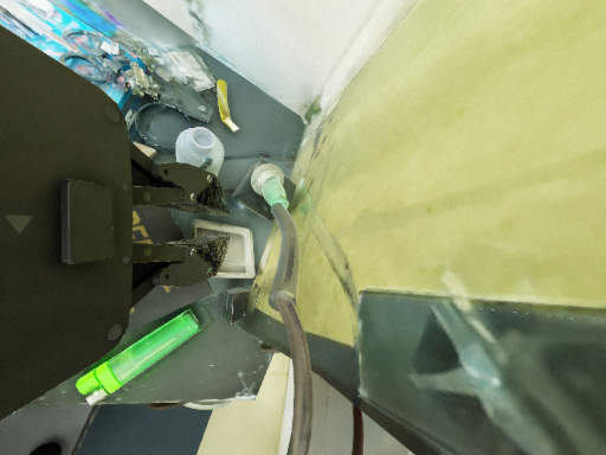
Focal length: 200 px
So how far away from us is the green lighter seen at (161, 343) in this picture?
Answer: 7.0 inches.
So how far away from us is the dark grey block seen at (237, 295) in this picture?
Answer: 7.4 inches.
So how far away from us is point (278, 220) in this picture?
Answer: 5.1 inches.
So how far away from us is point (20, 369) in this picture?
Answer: 1.7 inches.
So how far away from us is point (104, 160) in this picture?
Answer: 2.4 inches.
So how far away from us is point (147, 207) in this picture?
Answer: 6.6 inches.
